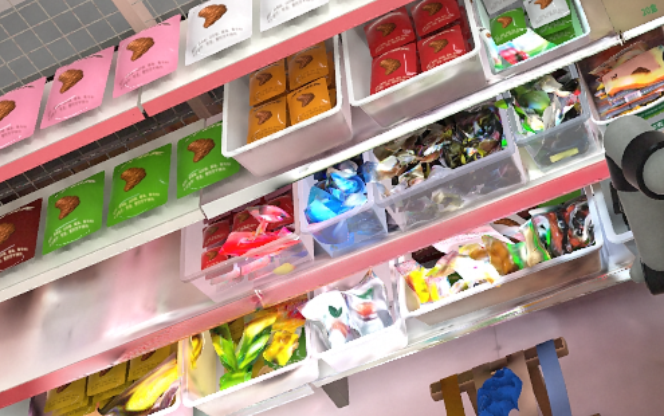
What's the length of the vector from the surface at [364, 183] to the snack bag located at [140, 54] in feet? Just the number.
1.7
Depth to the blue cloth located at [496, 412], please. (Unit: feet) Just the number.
7.9
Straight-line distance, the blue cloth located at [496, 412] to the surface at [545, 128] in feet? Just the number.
1.9
